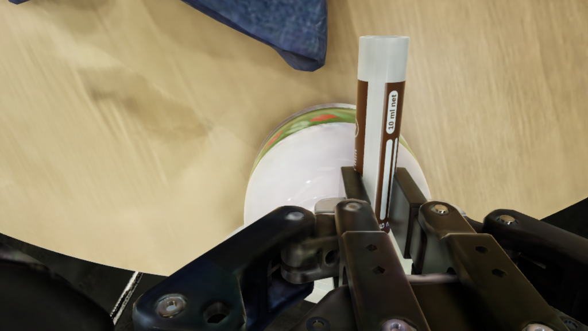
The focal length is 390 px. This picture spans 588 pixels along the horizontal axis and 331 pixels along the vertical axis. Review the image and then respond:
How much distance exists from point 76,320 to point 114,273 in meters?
0.612

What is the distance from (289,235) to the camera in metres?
0.111

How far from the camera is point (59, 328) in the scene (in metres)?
0.681

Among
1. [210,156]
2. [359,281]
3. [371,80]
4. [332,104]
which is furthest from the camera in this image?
[210,156]

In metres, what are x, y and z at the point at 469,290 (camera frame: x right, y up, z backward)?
(0.039, -0.028, -0.087)

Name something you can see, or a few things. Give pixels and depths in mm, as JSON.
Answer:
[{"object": "brown white marker", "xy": [379, 83], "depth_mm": 142}]

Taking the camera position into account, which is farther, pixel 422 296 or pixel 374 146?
pixel 374 146

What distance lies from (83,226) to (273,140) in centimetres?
18.5

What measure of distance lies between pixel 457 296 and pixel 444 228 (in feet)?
0.086

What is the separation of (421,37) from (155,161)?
206 millimetres

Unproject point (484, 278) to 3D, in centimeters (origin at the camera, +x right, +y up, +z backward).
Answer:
(4.1, -2.4, -8.5)

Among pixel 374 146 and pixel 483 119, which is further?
pixel 483 119

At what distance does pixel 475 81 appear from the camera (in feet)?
0.862

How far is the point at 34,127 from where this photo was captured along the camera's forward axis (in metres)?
0.289

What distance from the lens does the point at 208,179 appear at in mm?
299

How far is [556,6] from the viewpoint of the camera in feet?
0.798

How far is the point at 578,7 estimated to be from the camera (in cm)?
24.3

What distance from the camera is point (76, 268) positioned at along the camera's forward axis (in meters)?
1.251
